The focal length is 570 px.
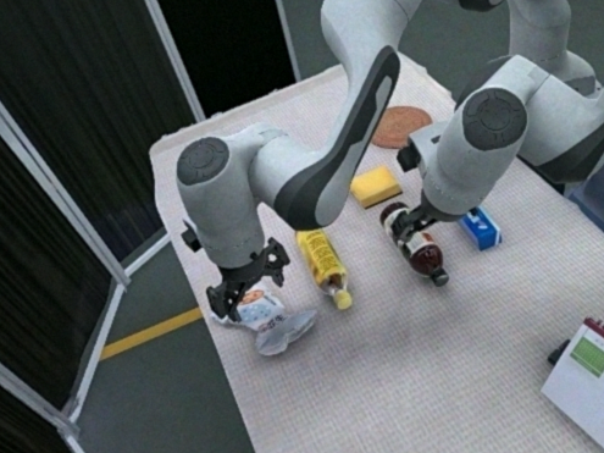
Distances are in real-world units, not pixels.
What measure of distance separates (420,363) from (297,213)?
36.3cm

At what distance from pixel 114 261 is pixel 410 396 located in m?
1.506

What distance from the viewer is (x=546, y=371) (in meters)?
0.847

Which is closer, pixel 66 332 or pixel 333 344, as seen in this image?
pixel 333 344

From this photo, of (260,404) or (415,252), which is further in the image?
(415,252)

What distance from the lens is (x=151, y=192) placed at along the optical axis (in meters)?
2.126

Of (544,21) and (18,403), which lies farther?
(18,403)

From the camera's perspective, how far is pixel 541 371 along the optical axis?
0.849 meters

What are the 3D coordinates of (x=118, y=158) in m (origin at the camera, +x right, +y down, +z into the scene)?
(-0.612, -0.228, 1.975)

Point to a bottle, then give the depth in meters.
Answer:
[334, 281], 0.994 meters

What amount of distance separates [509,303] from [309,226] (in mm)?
423

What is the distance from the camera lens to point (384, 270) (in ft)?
3.441

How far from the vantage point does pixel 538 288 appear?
3.117 ft

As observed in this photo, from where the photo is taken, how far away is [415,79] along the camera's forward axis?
1440 millimetres

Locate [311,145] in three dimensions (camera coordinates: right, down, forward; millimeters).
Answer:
(25, -187, 1346)

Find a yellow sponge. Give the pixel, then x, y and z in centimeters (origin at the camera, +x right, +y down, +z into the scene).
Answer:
(381, 181), at (16.4, -9.2, 117.2)

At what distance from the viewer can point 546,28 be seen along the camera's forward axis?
3.533 feet

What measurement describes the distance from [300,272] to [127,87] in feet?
3.685

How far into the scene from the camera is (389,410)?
2.825 ft
